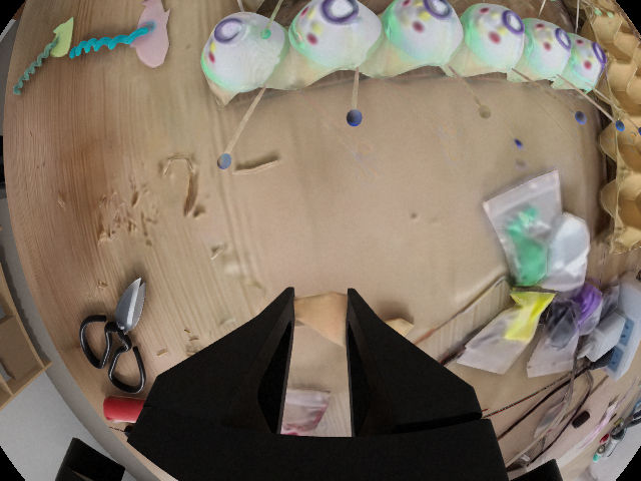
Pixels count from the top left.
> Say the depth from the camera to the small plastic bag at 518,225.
13 cm
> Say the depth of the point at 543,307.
14 cm
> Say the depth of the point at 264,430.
6 cm
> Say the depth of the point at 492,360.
16 cm
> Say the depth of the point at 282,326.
9 cm
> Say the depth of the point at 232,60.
9 cm
